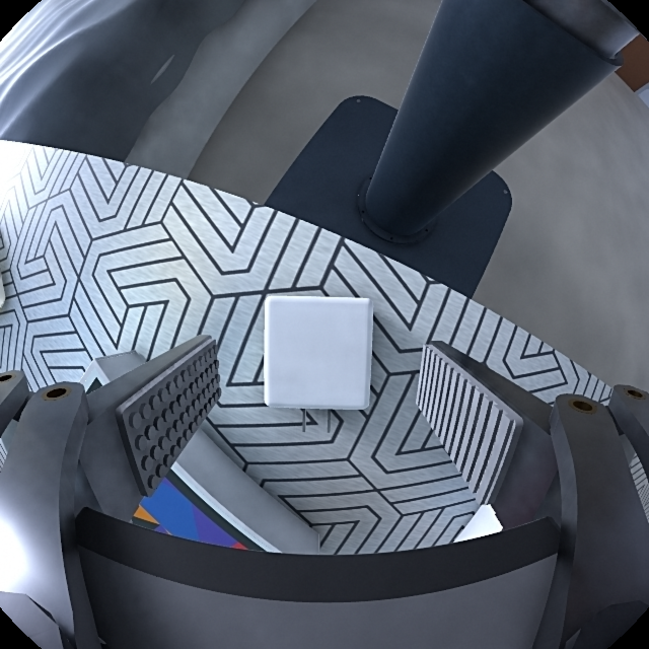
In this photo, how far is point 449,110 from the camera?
215 millimetres

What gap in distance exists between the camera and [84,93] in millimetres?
337

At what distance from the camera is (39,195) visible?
15.4 centimetres

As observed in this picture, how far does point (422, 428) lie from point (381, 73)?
1.286 m

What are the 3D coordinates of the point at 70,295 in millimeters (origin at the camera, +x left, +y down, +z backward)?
(183, -21, -158)

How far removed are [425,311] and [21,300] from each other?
31.4cm

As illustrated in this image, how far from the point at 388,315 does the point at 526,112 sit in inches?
8.81

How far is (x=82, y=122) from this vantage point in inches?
14.76

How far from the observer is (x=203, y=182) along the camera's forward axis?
879 millimetres

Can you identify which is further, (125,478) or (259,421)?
(259,421)

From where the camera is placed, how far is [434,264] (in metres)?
0.640

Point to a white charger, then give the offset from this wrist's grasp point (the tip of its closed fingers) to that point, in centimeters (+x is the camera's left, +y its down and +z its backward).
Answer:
(326, 373), offset (-0.2, 0.7, -2.8)

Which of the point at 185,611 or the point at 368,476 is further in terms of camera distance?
the point at 368,476

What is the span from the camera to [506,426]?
4.5cm

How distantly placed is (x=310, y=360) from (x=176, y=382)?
73 mm

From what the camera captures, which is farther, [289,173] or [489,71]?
[289,173]

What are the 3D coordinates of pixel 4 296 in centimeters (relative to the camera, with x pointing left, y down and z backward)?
(28.5, -2.5, -15.2)

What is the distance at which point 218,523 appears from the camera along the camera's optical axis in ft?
0.404
